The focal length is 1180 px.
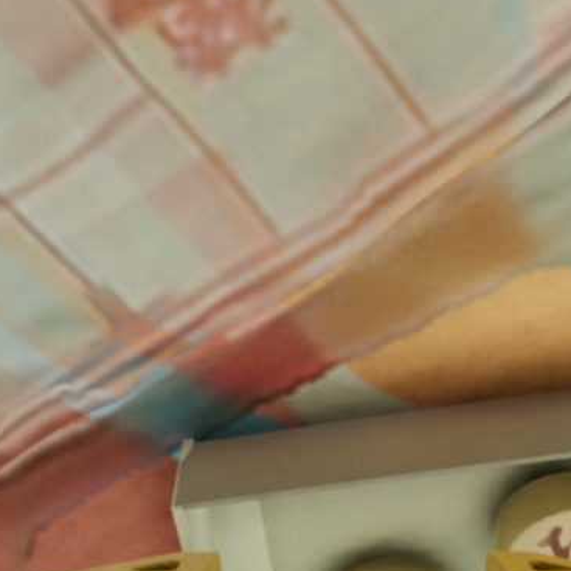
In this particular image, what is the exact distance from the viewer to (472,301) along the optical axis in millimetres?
195

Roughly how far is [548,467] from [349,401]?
0.04 m

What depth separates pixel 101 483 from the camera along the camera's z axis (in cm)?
21.6

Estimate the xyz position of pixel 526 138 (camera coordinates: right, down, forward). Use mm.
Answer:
(37, -22, 178)

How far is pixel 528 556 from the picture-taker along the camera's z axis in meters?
0.15

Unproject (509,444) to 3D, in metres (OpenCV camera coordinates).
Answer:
(0.037, 0.026, 0.192)

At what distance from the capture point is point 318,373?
20.2cm

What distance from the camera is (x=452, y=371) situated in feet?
0.66

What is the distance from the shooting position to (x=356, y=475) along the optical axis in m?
0.19

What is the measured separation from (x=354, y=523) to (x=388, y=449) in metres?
0.03

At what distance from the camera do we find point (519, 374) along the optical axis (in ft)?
0.67

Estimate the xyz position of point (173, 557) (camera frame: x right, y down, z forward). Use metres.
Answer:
(-0.014, 0.035, 0.154)

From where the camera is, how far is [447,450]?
7.60 inches

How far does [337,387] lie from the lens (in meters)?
0.20
